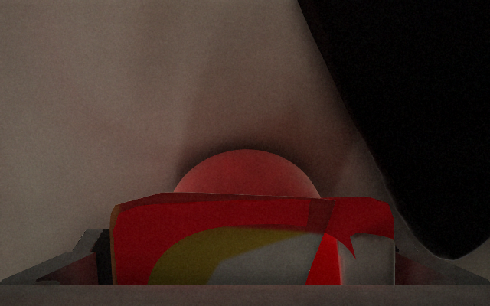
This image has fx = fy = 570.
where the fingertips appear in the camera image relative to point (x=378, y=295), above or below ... Above
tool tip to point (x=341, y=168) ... 4.3 cm
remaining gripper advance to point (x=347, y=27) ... 1.2 cm
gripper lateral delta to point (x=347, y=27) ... 2.9 cm to the right
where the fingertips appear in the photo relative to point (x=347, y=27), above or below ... Below
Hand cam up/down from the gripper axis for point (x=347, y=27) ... Up
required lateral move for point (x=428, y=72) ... Right
